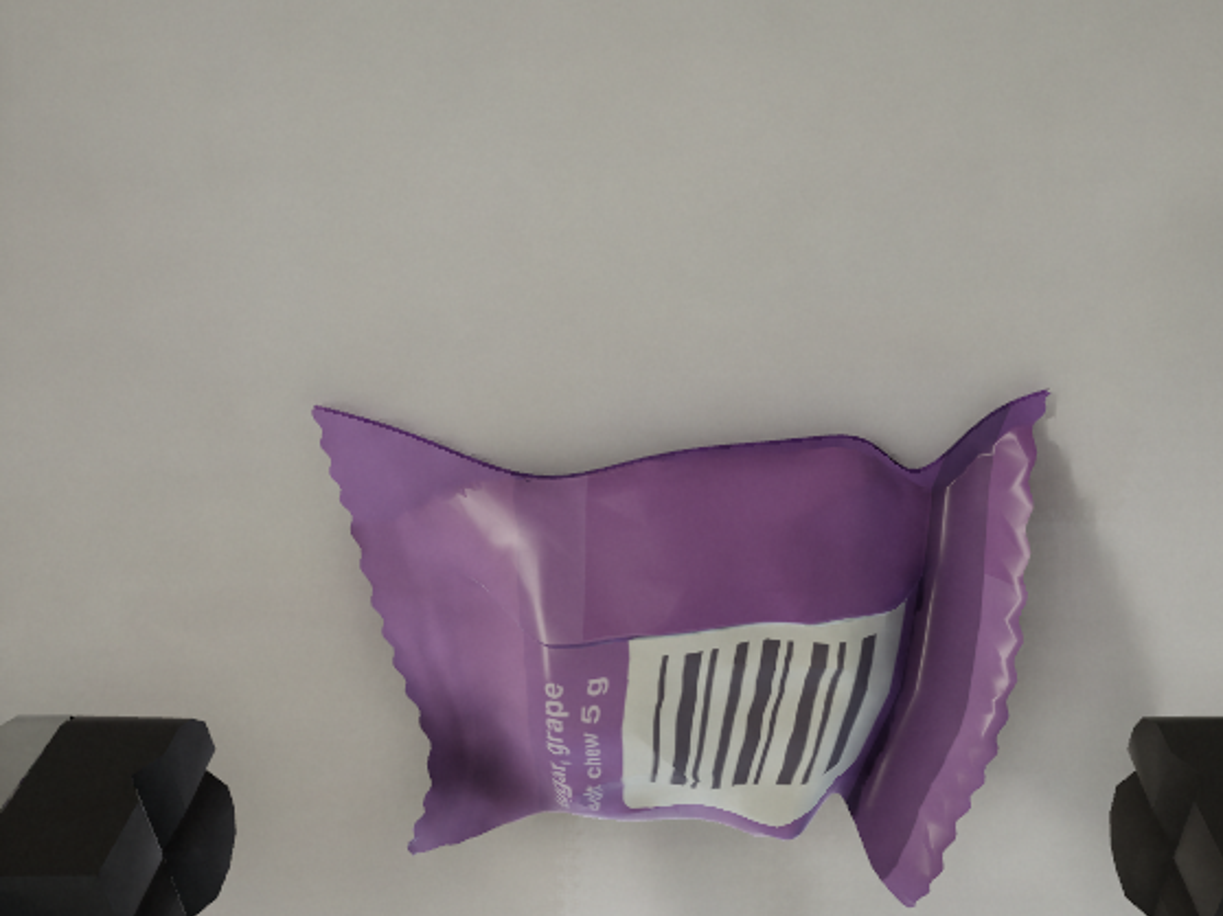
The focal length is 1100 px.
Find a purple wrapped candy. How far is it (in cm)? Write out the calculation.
Location: (730, 568)
Edge pixels: (392, 661), (1021, 646)
Size in pixels = sqrt((1021 - 392)**2 + (661 - 646)**2) = 629 px
True size ~ 6.0 cm
Depth = focal length * true size / size in pixels = 1100 * 6.0 / 629 = 10.5 cm
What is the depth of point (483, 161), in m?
0.086
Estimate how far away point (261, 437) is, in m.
0.101
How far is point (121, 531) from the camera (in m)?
0.108
